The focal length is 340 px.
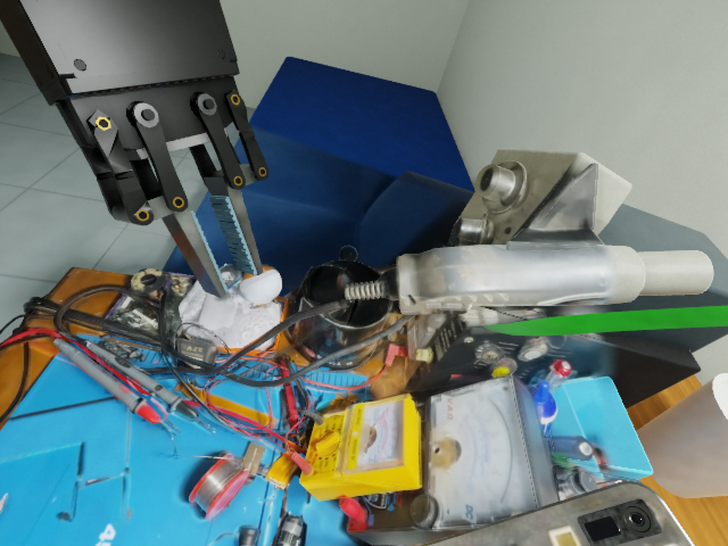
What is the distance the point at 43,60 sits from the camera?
14.5 centimetres

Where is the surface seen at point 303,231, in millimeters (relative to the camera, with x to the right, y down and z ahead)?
(-159, -108, 879)

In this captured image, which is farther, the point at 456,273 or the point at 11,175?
the point at 11,175

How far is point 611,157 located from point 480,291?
0.747m

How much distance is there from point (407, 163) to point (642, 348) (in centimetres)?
112.3

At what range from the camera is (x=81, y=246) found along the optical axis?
1.105m

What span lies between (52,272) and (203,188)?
0.617 m

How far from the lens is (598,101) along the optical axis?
0.762 meters

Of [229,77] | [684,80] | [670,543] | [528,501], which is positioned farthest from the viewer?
[684,80]

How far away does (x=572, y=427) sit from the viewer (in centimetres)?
25.4

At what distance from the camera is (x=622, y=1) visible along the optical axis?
29.16 inches

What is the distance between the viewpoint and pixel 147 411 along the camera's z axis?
283 millimetres

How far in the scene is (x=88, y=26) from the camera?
5.83 inches

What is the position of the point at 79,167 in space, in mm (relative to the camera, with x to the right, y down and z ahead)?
(-1159, -428, 1361)

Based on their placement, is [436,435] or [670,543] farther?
[436,435]

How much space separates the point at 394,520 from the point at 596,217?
0.232 m

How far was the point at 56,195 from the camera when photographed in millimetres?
1233
